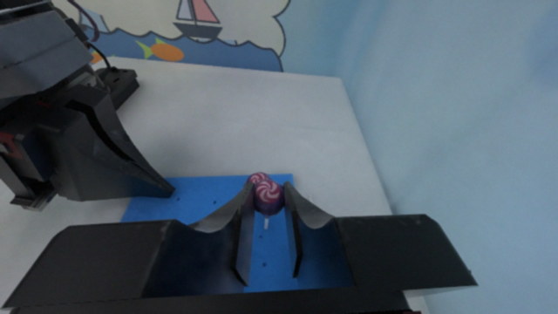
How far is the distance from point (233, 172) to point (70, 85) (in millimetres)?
170

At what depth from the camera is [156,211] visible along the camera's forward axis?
0.674 ft

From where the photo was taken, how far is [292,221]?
86 millimetres

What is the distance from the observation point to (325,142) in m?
0.313

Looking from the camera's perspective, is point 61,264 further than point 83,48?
No

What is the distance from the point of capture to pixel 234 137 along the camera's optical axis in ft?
1.004

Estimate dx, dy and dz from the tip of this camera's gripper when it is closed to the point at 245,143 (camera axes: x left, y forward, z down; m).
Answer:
(0.046, 0.155, -0.040)

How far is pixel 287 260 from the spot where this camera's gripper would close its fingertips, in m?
0.094

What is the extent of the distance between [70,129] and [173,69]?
395mm

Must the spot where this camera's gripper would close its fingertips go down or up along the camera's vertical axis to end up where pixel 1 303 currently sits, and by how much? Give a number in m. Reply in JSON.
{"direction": "down", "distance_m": 0.105}

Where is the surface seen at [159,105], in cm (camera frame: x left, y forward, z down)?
(22.5, 34.8, -9.8)

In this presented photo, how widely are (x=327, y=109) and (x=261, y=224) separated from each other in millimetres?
272

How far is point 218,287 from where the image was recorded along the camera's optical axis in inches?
2.39

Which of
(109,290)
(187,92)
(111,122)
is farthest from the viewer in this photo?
(187,92)

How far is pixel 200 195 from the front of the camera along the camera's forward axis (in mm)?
222

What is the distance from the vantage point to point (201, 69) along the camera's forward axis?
0.453 m

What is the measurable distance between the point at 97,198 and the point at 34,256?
0.274 ft

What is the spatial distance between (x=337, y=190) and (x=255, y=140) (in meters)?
0.149

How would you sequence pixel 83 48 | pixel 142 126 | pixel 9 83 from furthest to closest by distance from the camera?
1. pixel 142 126
2. pixel 83 48
3. pixel 9 83

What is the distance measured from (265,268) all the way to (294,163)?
145mm

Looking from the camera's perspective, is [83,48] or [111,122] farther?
[111,122]

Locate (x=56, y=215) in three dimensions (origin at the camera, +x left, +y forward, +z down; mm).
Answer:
(249, 206, 65)

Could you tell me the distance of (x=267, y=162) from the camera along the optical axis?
0.905 feet

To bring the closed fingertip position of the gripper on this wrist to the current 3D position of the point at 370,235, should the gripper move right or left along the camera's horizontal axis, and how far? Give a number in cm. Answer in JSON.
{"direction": "right", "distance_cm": 2.5}

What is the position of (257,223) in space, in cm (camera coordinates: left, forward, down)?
(2.4, 20.4, 7.4)

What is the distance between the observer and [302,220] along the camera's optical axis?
7.4 cm

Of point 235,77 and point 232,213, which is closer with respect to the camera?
point 232,213
